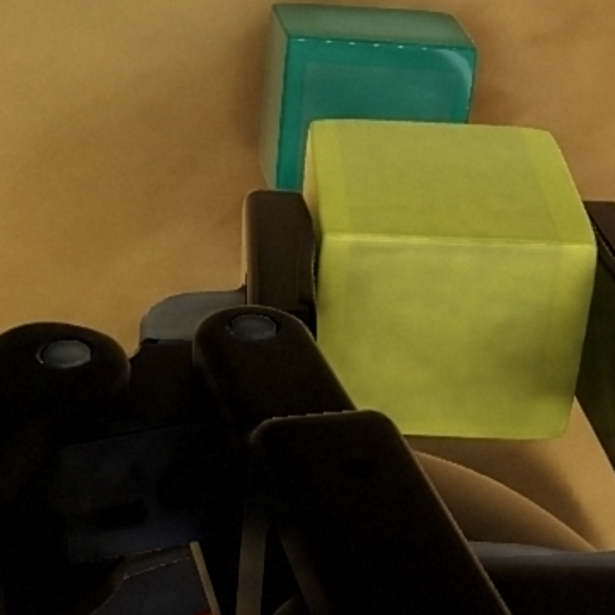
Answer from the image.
<question>Which is the far one, the spot at (114,33) or the spot at (355,241)?</question>
<answer>The spot at (114,33).</answer>
<question>Verify: the spot at (564,218) has smaller depth from the camera than the spot at (62,278).</question>
<answer>Yes.</answer>
<question>how far between the spot at (48,365) and the spot at (62,278)</question>
<answer>147mm.</answer>
<question>depth of the spot at (489,7)</question>
<answer>236mm.</answer>
<question>From where this photo was taken, how far away is the spot at (605,227)?</question>
<answer>157mm.</answer>
<question>please estimate depth for the spot at (48,365)</question>
<answer>113mm.</answer>
<question>Distance of the spot at (355,241) relative to the spot at (605,227)?</question>
<answer>33mm.</answer>
